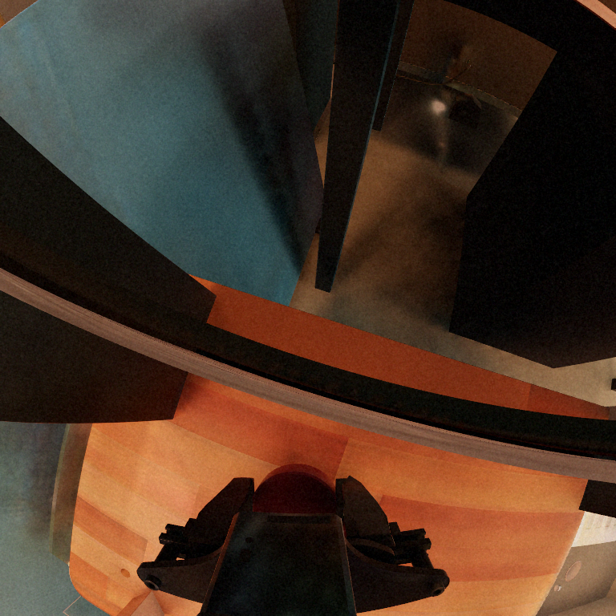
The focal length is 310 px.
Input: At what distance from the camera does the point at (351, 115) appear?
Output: 0.247 meters
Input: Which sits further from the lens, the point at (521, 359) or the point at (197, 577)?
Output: The point at (521, 359)
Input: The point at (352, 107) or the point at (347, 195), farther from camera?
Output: The point at (347, 195)
